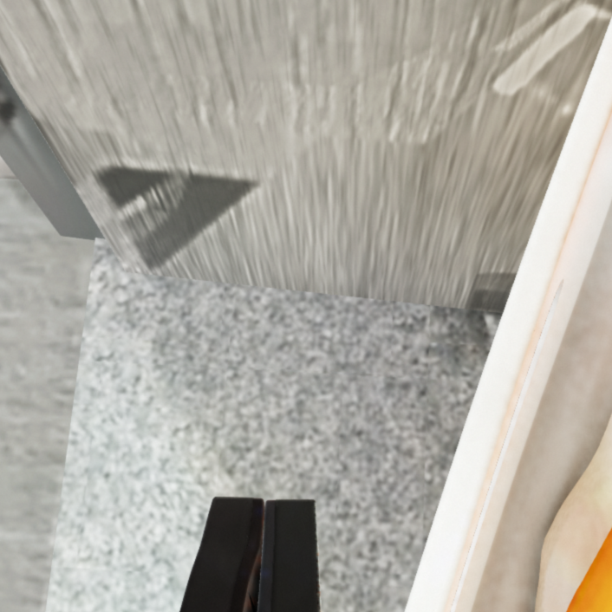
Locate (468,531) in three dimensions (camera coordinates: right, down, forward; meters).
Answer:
(0.030, 0.041, 0.187)

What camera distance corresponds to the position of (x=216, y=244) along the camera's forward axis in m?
0.946

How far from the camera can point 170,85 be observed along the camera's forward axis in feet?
2.174

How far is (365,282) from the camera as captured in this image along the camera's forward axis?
995 mm

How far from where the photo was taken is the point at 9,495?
1.010 m

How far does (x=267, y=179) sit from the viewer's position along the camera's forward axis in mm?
786

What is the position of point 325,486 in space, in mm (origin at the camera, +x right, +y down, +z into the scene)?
(19, 174, 992)

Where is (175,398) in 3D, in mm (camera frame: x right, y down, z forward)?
(-128, 91, 1022)

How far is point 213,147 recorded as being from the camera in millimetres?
745

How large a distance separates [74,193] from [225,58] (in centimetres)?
37.6

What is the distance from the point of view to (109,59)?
64.0 cm

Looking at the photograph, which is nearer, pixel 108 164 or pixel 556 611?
pixel 556 611

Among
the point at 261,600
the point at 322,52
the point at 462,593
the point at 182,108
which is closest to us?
the point at 261,600

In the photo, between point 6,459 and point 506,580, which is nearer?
point 506,580

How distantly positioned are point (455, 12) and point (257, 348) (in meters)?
0.544

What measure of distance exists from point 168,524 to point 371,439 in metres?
0.210

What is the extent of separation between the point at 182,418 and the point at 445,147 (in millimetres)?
443

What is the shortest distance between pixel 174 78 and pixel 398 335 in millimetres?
452

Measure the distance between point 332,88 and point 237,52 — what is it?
0.065m

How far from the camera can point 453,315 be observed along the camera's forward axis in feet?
3.397

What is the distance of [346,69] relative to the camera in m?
0.615

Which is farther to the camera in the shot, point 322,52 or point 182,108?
point 182,108

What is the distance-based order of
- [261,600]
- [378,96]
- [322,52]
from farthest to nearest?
[378,96] > [322,52] > [261,600]
